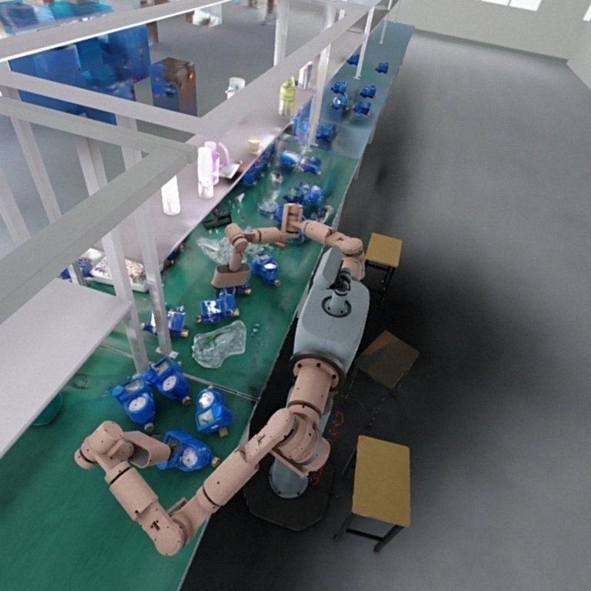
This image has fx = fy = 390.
The direct distance between the surface at (125, 145) and the stool near (381, 478) works out to 5 ft.
In camera coordinates, the stool near (381, 478) has a depth of 6 ft.
The direct distance between the surface at (301, 72) and the blue water meter near (132, 399) works out to 8 ft.
Along the optical axis, the surface at (301, 72) is offset behind the surface at (300, 226) by 4 ft.
From where the picture was taken, the blue water meter near (132, 399) is about 5 ft away.
